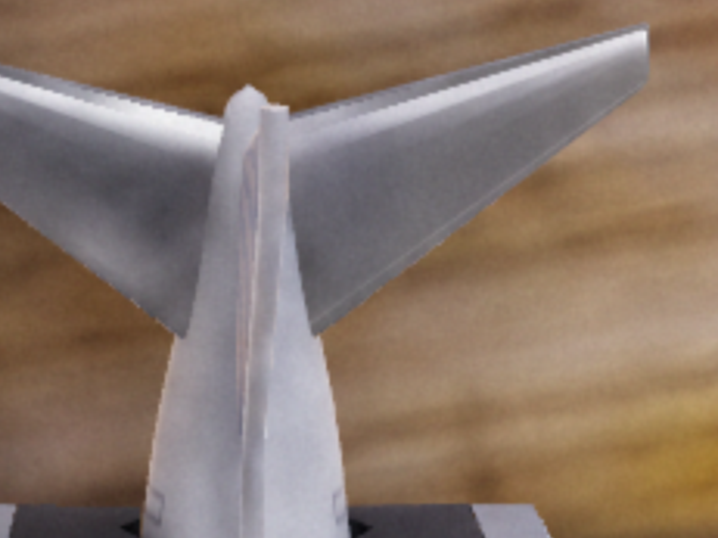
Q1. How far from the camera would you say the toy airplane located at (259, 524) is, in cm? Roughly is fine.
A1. 15

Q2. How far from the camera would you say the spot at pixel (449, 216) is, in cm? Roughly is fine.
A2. 16

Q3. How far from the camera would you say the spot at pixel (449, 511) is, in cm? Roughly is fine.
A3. 17

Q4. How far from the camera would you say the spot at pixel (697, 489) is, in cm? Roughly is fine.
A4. 21

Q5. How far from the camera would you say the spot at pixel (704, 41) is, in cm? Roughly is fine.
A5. 20

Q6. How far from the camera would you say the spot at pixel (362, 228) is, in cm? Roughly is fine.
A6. 16

